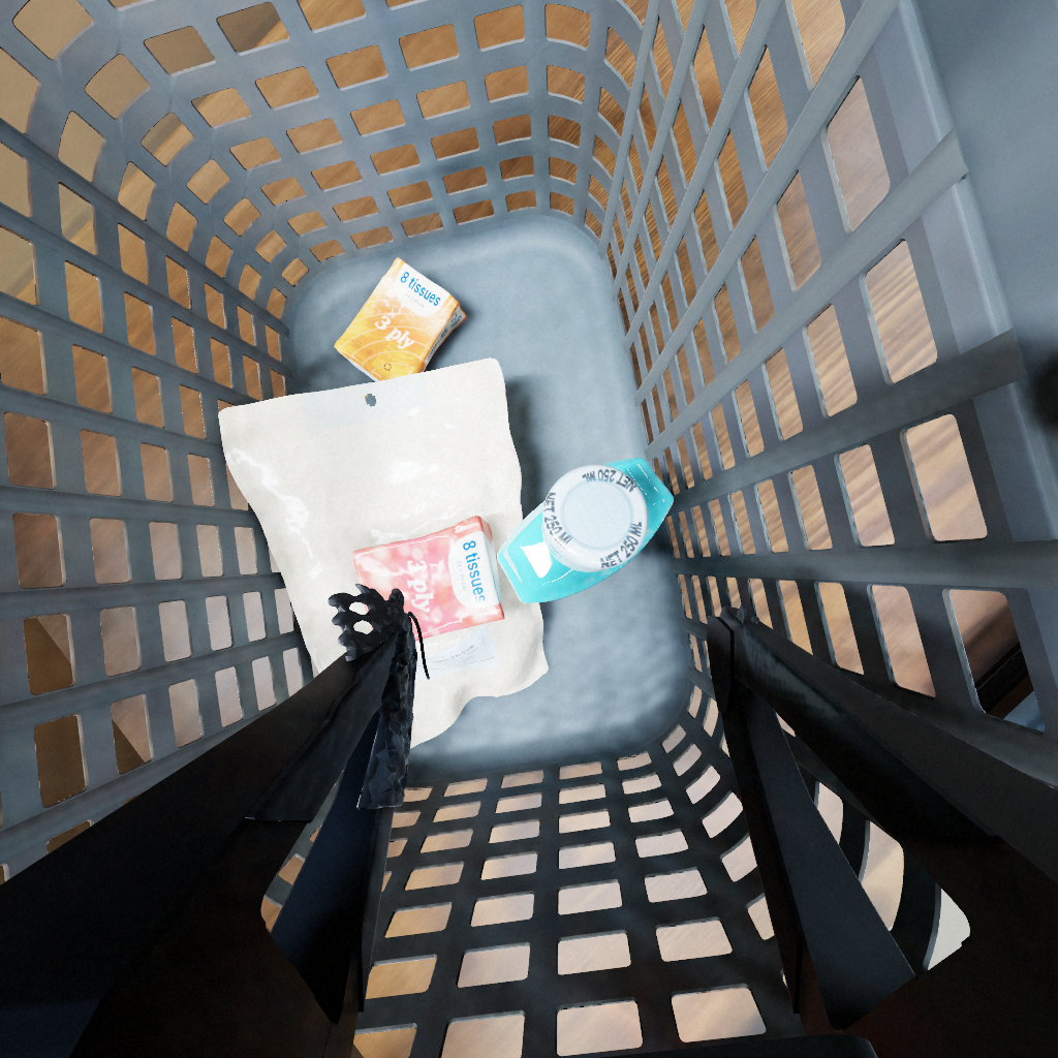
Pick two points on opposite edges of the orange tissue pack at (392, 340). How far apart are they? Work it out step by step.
True size ~ 7.5 cm
Opposite edges: (368, 375), (434, 283)
Size in pixels = sqrt((434 - 368)**2 + (375 - 283)**2) = 113 px
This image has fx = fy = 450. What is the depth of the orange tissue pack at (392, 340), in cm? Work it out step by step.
Distance = focal length * true size / size in pixels = 450 * 7.5 / 113 = 29.9 cm
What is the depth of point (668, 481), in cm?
25.9
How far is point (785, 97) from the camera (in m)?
0.11
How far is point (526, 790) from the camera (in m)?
0.26
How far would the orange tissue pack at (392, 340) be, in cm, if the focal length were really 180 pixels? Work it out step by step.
Distance = focal length * true size / size in pixels = 180 * 7.5 / 113 = 11.9 cm
